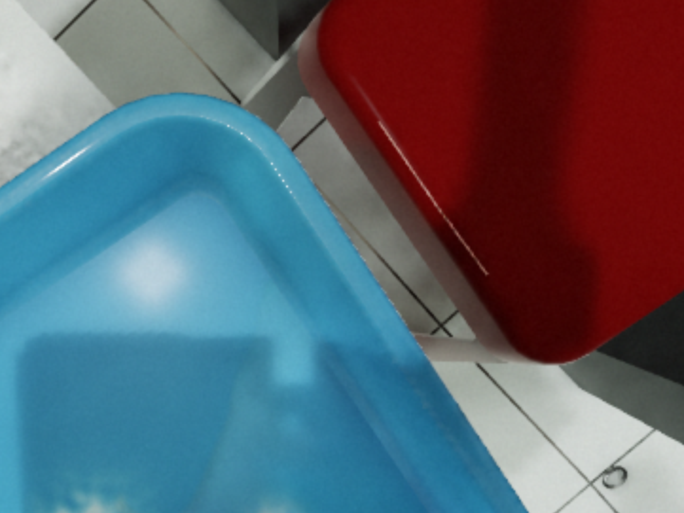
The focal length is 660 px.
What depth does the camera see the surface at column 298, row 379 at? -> 0.175 metres
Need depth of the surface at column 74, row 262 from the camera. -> 0.168 metres
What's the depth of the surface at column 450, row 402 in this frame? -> 0.151 metres
